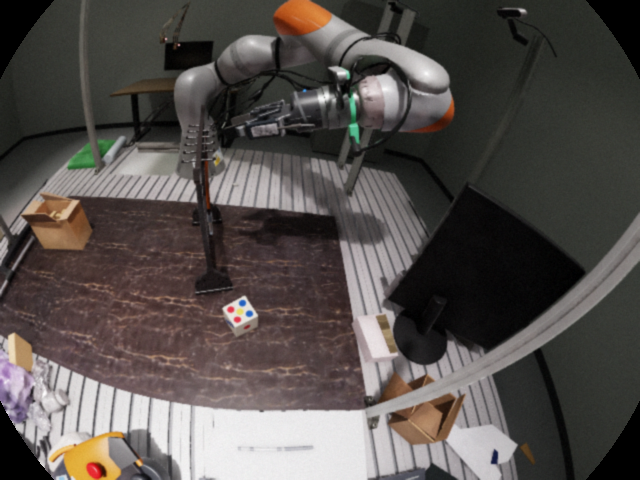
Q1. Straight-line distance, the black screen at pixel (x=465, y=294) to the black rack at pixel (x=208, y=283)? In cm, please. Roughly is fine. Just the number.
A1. 57

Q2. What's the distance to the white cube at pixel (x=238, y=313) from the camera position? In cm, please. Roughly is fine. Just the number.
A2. 46

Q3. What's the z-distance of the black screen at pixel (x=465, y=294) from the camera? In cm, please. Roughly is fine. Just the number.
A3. 46

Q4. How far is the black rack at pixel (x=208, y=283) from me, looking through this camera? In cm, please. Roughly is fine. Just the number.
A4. 50

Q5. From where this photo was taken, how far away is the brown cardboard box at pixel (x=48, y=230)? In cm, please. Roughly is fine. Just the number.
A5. 40

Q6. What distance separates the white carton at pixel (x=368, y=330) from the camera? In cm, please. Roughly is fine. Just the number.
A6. 52

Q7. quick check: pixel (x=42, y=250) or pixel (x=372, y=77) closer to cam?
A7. pixel (x=372, y=77)

